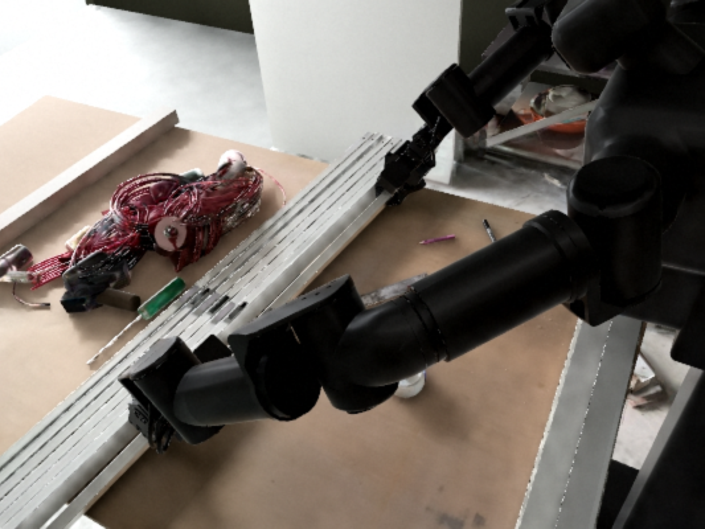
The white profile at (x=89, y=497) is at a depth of 3.3 feet.
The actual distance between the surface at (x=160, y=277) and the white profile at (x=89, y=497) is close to 1.7 feet.
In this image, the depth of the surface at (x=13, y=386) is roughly 4.0 feet.
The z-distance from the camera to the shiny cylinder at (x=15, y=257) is 4.6 feet.
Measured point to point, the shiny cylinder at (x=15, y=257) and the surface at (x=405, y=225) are 2.9 feet apart.
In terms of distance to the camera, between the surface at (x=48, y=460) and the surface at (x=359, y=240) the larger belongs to the surface at (x=359, y=240).
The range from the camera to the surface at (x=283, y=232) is 4.5 feet.
